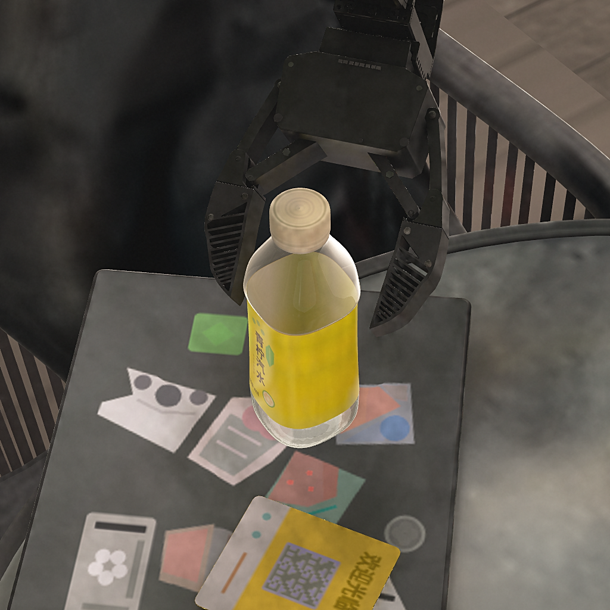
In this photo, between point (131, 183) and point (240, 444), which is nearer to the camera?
point (240, 444)

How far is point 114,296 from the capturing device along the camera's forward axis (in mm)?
1134

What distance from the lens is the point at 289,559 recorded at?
100.7cm

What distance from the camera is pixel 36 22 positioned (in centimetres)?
116.8

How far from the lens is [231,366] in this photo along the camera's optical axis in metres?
1.097

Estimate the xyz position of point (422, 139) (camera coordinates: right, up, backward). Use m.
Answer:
(0.064, 0.090, -1.016)

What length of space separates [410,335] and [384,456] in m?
0.091

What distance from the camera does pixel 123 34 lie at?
1206mm

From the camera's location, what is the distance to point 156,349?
1.106 meters

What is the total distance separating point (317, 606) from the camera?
0.987 m

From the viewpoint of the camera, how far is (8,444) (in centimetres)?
147.7

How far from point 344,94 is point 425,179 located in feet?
1.223

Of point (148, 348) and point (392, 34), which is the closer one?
point (392, 34)

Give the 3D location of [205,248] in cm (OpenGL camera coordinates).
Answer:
(-6.6, 3.8, -124.5)

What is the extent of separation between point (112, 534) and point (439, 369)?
0.711 feet

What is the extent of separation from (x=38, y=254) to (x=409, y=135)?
0.334 metres
